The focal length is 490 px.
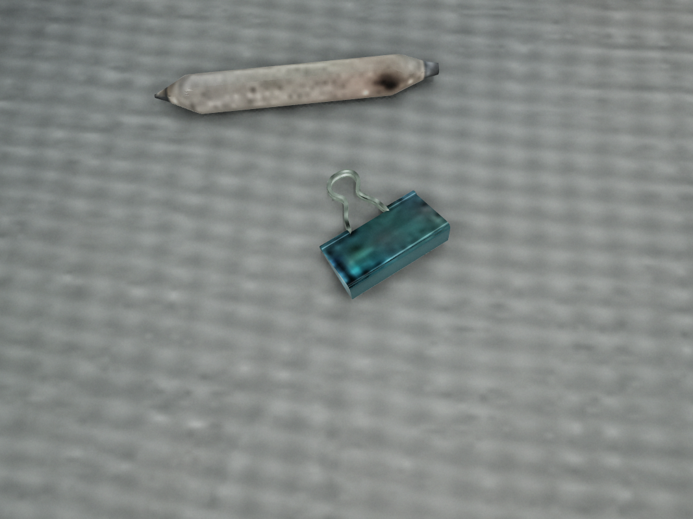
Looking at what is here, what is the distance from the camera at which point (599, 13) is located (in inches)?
6.74

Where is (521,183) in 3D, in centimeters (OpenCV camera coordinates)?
(5.5, -2.4, 15.5)

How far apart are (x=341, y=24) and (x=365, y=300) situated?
9.8 centimetres

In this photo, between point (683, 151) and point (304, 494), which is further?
point (683, 151)

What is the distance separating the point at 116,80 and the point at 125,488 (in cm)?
12.9

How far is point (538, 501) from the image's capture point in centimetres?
13.1

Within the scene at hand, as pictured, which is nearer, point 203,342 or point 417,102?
point 203,342

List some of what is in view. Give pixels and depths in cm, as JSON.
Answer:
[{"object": "beige pen", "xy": [199, 98], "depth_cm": 15.5}]

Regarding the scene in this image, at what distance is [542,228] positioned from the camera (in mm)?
151

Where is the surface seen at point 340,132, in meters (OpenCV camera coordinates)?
(-0.002, -0.042, 0.161)

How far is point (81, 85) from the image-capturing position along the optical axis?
6.56 inches

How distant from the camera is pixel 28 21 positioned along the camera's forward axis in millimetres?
174

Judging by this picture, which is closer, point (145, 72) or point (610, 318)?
point (610, 318)

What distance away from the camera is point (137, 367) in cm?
14.1

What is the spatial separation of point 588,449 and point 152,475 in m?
0.12

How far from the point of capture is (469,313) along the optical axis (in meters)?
0.14

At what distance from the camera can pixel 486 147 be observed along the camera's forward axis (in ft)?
0.52

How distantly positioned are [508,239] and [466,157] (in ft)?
0.10
